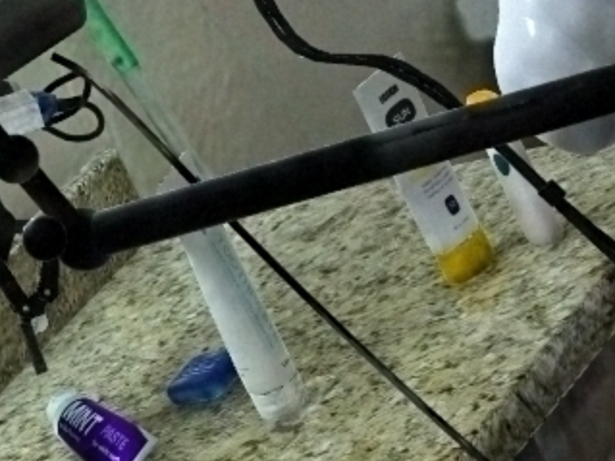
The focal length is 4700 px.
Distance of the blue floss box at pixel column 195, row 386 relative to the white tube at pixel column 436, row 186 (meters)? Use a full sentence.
Taking depth into account, the white tube at pixel column 436, row 186 and the blue floss box at pixel column 195, row 386 are 0.22 metres apart.
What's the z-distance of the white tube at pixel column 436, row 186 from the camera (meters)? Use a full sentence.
Relative to the camera, the white tube at pixel column 436, row 186 sits at a depth of 3.35 metres.
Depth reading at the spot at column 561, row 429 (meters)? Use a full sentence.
The spot at column 561, row 429 is at a depth of 3.24 metres.
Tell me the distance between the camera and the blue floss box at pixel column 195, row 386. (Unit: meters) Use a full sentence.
The estimated depth of the blue floss box at pixel column 195, row 386 from the camera is 3.37 metres.
